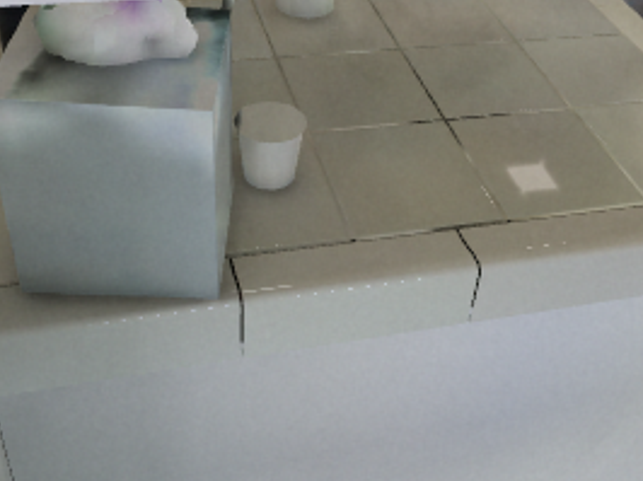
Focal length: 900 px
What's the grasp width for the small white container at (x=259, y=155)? approx. 4.1 centimeters
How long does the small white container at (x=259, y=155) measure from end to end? approx. 6.1 centimeters
